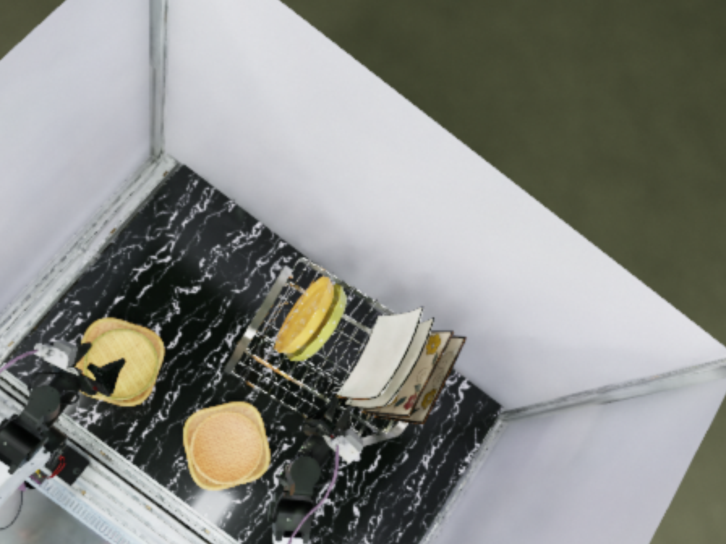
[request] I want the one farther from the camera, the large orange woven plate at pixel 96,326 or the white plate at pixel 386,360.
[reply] the large orange woven plate
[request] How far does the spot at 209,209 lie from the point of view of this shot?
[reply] 2.21 m
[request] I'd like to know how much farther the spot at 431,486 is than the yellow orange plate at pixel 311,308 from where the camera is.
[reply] 0.37 m
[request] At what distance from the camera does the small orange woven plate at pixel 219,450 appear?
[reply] 2.03 m
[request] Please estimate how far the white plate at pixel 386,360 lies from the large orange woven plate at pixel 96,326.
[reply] 0.77 m
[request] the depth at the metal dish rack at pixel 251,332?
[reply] 1.73 m
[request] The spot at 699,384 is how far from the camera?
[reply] 1.49 m
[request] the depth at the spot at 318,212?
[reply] 1.99 m
